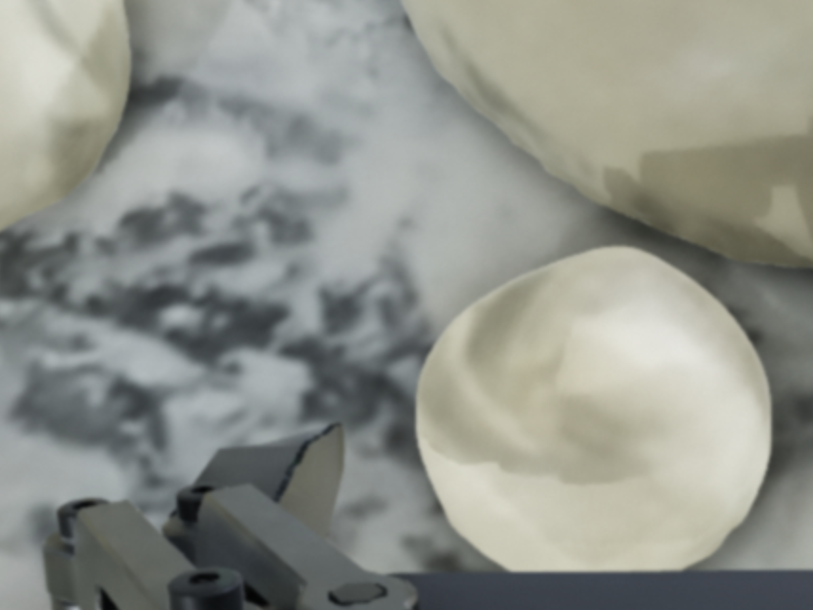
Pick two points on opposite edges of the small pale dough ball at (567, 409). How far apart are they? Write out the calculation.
Real size: about 6.1 cm
Edge pixels: (416, 409), (770, 409)
Size in the image = 770 - 416 = 354 px
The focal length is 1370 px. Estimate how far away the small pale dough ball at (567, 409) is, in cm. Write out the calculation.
Depth = focal length * real size / size in the image = 1370 * 6.1 / 354 = 23.6 cm
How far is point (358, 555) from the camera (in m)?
0.245
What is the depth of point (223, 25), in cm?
29.9
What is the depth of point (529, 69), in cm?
26.0
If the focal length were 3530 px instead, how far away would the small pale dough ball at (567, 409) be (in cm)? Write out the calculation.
Depth = focal length * real size / size in the image = 3530 * 6.1 / 354 = 60.8 cm
